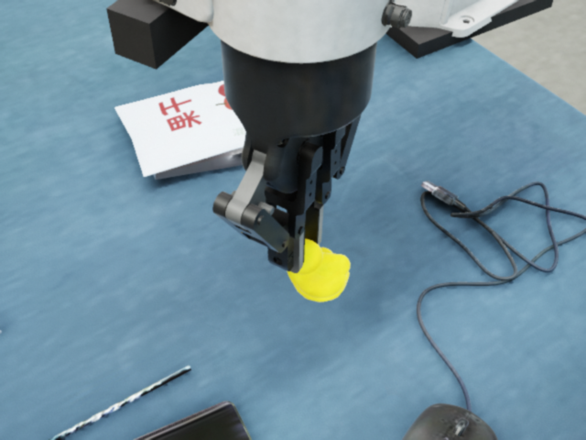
When you look at this photo, can you tell me which of the two, pixel <388, 356> or the black cable at <443, 192>, is positioned farther away from the camera that took it?
A: pixel <388, 356> B: the black cable at <443, 192>
B

I want to know how far the yellow rubber duck at <317, 280> is from the camera.
A: 180 mm B: 112 mm C: 465 mm D: 289 mm
C

is the camera less than 2000 mm away from pixel <474, 33>
A: Yes B: No
A

I'm wondering how far the yellow rubber duck at <317, 280> is from the black cable at <443, 192>.
A: 229 mm B: 133 mm
A

Which of the two, pixel <352, 412> or pixel <336, 230>, is further from the camera?
A: pixel <336, 230> B: pixel <352, 412>
A

What distance is pixel <113, 304> from the camera at?
A: 176 mm B: 1071 mm C: 321 mm D: 586 mm
D

Kindly provide the distance between pixel <388, 356> and pixel <342, 385>.
A: 26 mm B: 43 mm
B

Is pixel <461, 272> nearer than 300 mm to the camera or not?
A: Yes B: No
B

